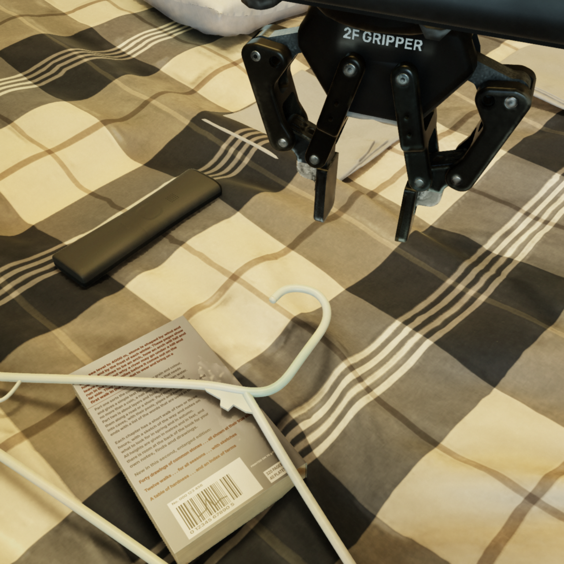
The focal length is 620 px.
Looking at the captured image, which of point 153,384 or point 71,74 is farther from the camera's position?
point 71,74

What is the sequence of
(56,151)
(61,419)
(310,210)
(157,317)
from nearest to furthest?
(61,419) → (157,317) → (310,210) → (56,151)

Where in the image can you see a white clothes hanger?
(228, 399)

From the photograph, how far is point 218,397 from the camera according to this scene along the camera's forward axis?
1.508 feet

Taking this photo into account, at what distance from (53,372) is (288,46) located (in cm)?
34.3

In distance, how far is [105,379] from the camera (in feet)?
1.561

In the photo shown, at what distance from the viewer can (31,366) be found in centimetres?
51.4

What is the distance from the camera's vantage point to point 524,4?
16.7cm

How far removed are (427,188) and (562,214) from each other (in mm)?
406

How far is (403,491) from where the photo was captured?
1.460ft

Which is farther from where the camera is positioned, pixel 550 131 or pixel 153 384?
pixel 550 131

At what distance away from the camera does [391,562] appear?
416 mm

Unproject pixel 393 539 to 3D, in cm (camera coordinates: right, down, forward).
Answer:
(7.7, 17.8, 43.0)

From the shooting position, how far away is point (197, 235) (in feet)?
2.061

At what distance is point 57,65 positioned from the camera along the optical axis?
840 millimetres

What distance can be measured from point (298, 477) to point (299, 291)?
159mm

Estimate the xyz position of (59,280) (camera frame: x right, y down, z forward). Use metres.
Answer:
(-0.211, -0.002, 0.589)

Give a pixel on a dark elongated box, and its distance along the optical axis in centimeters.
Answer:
(105,257), 59.0 centimeters

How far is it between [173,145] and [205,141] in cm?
4.0
